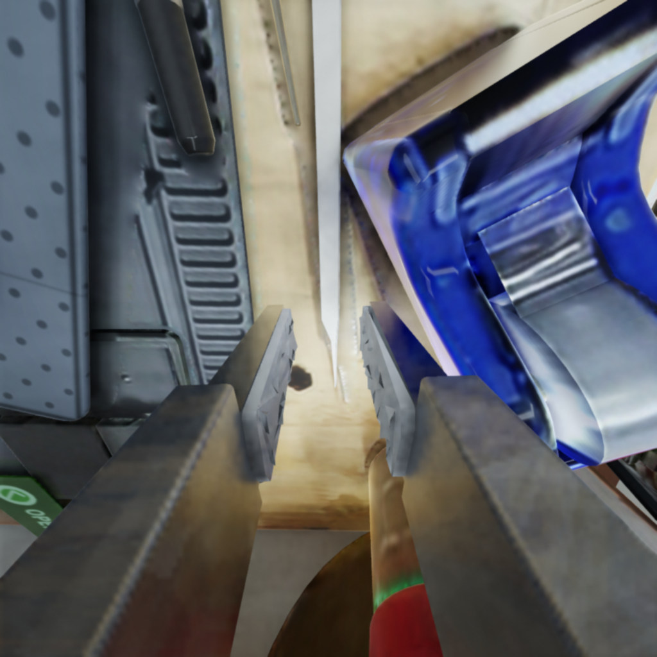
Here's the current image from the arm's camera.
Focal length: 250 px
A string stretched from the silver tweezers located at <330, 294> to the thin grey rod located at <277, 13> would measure 2.5 inches.
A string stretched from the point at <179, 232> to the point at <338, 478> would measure 5.1 inches.
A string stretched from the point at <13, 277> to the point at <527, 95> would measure 4.7 inches.
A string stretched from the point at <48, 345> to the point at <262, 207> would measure 3.1 inches.
